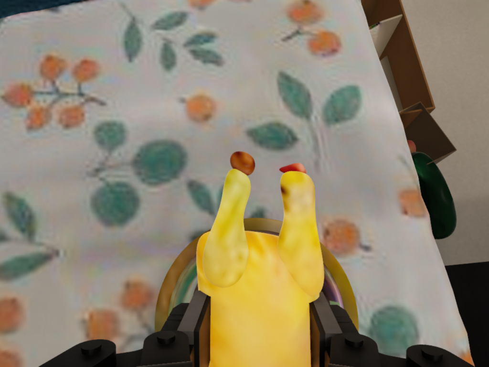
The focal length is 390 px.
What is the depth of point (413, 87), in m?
0.786
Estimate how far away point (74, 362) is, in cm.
9.5
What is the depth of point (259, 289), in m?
0.133
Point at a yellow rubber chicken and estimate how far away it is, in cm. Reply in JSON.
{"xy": [259, 292], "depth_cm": 13.3}
